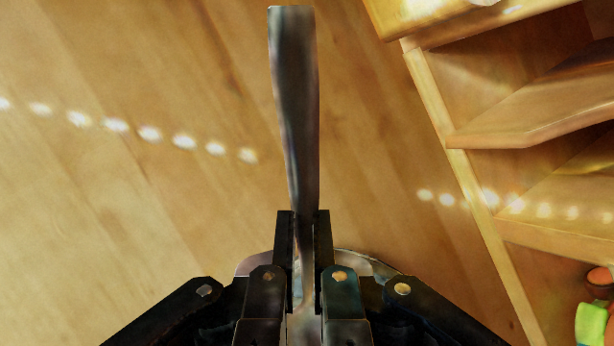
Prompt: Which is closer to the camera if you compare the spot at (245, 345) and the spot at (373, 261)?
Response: The spot at (245, 345).

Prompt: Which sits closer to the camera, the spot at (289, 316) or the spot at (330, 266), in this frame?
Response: The spot at (330, 266).

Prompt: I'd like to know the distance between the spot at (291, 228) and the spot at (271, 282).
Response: 33 millimeters.

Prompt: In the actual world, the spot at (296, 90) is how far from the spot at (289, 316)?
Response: 121 millimeters.

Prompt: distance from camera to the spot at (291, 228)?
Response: 173 millimeters.

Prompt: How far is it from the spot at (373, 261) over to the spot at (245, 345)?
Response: 319 millimeters.

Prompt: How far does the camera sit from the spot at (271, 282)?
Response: 143 millimeters.

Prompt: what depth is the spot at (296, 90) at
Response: 159 millimeters.

